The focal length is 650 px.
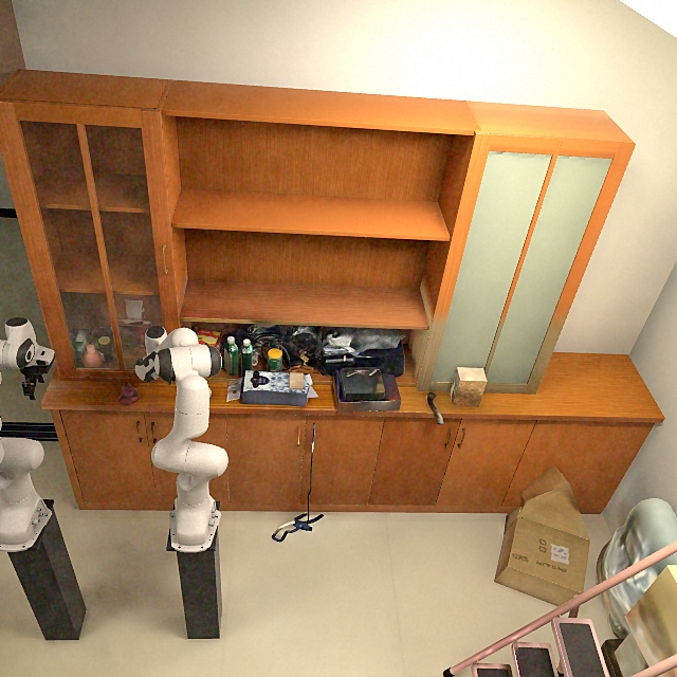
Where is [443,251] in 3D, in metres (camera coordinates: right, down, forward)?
(0.425, -0.352, 2.624)

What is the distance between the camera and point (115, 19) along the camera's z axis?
2.237 meters

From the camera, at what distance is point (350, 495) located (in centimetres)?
337.8

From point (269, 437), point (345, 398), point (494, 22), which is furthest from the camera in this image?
point (269, 437)

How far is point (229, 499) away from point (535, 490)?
159.3 cm

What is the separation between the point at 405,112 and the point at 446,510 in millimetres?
2132

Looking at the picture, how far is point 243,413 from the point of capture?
9.447 ft

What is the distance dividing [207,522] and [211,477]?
0.236 m

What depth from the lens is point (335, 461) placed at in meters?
3.194

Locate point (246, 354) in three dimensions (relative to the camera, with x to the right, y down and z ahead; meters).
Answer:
(-0.404, 0.072, 2.872)

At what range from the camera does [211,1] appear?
2.216 meters

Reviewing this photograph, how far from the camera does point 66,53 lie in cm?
229.9

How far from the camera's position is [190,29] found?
226.9cm

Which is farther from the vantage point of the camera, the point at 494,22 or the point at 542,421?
the point at 542,421

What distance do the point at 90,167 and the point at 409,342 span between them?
5.478 feet

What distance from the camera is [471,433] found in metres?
3.107

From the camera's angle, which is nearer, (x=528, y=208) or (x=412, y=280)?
(x=528, y=208)
